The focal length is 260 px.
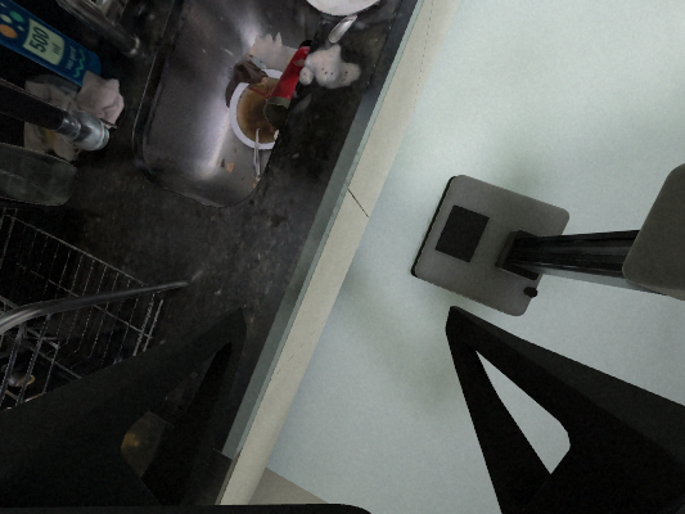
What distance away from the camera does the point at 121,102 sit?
508mm

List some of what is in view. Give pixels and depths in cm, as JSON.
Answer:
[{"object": "blue cleaner bottle", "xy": [46, 48], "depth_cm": 44.7}]

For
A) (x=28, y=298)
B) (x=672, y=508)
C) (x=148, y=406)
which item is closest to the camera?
(x=672, y=508)

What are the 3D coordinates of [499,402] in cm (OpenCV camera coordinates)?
(5.5, 5.0, 8.9)

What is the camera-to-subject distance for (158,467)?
8.0 cm

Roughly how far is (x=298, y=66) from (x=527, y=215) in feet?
3.222

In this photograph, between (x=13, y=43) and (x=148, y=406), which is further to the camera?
(x=13, y=43)

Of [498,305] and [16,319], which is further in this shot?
[498,305]

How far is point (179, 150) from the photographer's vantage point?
0.627 m

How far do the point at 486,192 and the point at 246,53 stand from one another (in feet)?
3.076

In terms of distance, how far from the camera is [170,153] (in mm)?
607

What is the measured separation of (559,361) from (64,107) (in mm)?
777

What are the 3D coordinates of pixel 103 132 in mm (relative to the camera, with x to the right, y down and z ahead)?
(-333, -175, 377)

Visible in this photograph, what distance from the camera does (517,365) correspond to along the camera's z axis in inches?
2.73

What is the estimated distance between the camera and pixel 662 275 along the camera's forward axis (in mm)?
292

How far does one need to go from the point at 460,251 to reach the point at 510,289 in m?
0.250

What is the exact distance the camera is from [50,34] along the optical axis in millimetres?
447

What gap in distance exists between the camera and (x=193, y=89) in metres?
0.598
